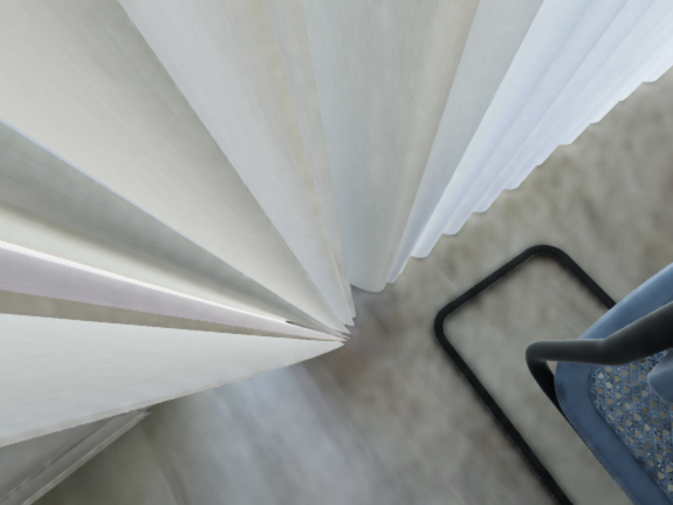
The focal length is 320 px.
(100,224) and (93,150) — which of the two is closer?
(100,224)

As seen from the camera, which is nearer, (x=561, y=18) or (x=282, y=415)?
(x=561, y=18)

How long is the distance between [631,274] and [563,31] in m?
0.878

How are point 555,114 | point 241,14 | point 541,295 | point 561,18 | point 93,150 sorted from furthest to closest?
point 541,295 > point 555,114 > point 561,18 > point 93,150 > point 241,14

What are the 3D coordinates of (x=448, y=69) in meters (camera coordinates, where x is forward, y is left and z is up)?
(0.172, -0.059, 0.097)

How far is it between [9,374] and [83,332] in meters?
0.052

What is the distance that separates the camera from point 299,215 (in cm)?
15.4

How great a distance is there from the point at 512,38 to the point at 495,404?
2.738 feet

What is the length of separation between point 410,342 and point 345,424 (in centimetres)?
27.1

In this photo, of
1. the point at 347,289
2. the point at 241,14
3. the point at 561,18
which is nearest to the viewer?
the point at 241,14

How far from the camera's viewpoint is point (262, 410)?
0.842 m

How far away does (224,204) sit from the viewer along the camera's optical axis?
0.097 m

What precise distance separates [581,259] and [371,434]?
2.394 feet

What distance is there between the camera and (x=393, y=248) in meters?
0.492

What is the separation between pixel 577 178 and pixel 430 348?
2.180 feet

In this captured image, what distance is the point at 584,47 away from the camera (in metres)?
0.364

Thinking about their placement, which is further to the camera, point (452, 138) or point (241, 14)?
point (452, 138)

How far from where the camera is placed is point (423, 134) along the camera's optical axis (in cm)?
22.1

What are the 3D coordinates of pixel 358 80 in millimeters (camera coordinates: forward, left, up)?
(183, -12, 99)

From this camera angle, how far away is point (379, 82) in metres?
0.180

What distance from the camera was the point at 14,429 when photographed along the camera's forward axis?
0.061 m

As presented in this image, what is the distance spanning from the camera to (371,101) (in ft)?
0.642

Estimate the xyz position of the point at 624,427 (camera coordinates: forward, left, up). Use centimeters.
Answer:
(38.5, -33.0, -20.2)
